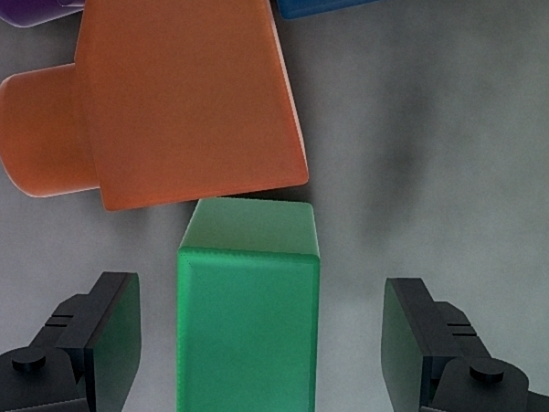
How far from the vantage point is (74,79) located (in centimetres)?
13.4

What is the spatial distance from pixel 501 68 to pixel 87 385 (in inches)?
4.45

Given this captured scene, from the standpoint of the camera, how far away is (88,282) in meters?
0.182

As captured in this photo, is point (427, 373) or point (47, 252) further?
point (47, 252)

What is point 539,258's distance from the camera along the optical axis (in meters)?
0.179

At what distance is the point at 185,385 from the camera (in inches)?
5.70

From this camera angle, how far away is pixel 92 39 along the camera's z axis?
0.416ft

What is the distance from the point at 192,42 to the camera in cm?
12.7

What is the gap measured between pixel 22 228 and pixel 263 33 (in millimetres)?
88

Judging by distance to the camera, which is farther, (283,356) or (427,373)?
(283,356)

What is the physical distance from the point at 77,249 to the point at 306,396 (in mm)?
71

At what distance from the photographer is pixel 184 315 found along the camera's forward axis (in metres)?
0.141

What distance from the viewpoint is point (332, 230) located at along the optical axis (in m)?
0.177

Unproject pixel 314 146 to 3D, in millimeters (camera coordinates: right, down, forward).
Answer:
(10, -14, 172)

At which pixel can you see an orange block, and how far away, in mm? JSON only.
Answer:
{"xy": [145, 121], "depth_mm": 131}

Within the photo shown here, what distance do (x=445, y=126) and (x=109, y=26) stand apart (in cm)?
8.3

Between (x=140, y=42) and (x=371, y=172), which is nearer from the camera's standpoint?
(x=140, y=42)

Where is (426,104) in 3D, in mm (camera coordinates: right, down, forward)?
(35, -24, 169)

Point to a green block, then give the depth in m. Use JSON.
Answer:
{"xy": [270, 250], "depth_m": 0.139}
